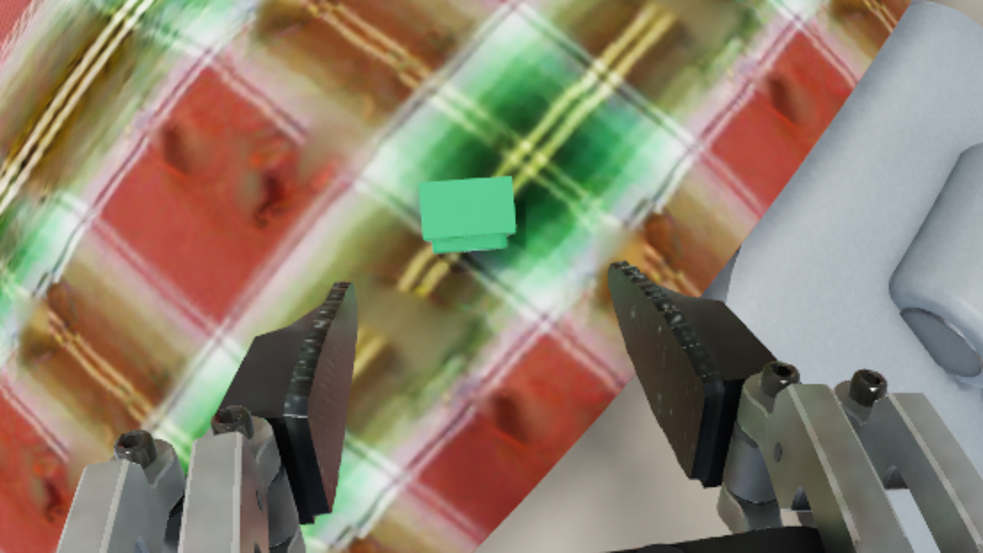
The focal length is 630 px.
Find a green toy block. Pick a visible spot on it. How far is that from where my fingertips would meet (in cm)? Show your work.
Where the fingertips would meet: pixel (480, 289), depth ≈ 14.1 cm
Green toy block: pixel (463, 203), depth ≈ 18.7 cm
Ahead = object depth - fingertip depth = 18.7 - 14.1 = 4.6 cm
Right of the fingertips ≈ -0.3 cm
Down from the fingertips ≈ -3.0 cm
Straight-line distance = √(ahead² + right² + down²) = √(4.6² + (-0.3)² + (-3.0)²) = 5.5 cm
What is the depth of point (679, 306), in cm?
10.4
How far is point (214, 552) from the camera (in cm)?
4.9
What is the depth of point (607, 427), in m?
0.76
